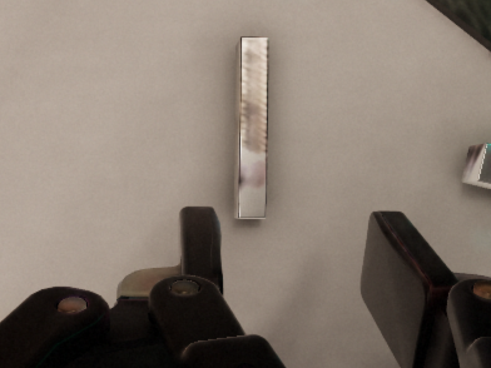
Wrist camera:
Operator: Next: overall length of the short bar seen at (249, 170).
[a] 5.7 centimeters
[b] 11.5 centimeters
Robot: [a]
